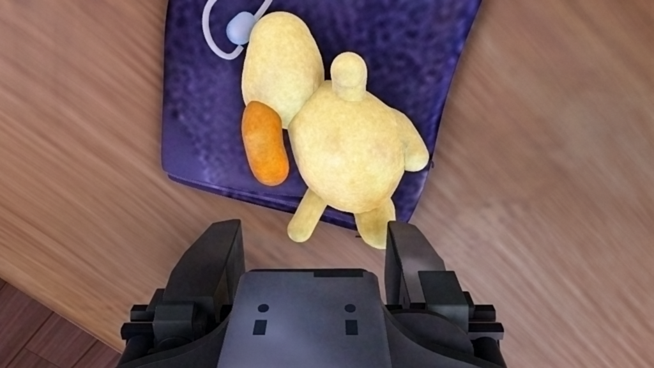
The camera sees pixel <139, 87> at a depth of 19.7 cm.
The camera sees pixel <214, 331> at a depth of 10.7 cm.
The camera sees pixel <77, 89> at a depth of 19.7 cm.
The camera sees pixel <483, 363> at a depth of 11.1 cm.
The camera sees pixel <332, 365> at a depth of 7.8 cm.
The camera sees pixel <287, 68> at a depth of 15.6 cm.
